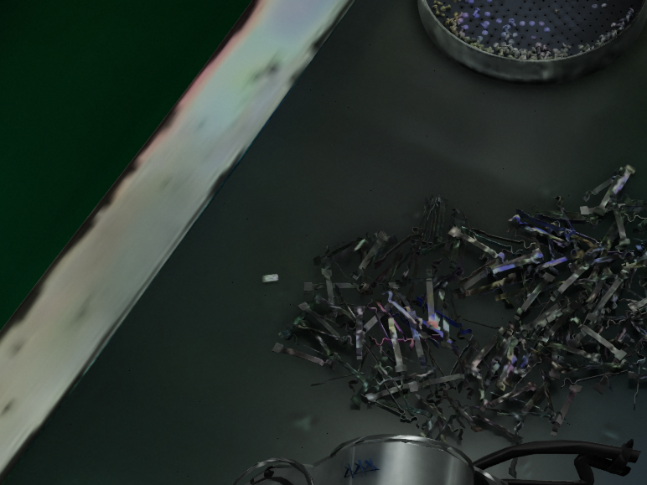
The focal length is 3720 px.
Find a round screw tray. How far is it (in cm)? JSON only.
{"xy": [577, 30], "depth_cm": 189.7}
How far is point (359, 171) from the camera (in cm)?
186.3
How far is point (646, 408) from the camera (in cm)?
176.7
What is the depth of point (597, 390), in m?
1.771
